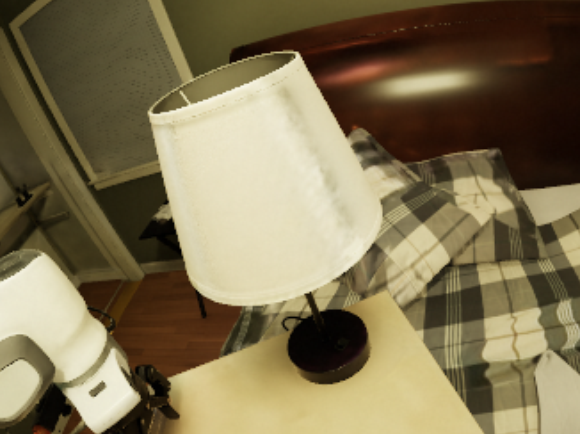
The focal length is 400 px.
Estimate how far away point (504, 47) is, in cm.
120.1
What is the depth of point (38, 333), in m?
0.301
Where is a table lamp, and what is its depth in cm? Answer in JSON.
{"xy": [264, 180], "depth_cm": 29.7}
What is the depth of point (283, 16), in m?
1.490
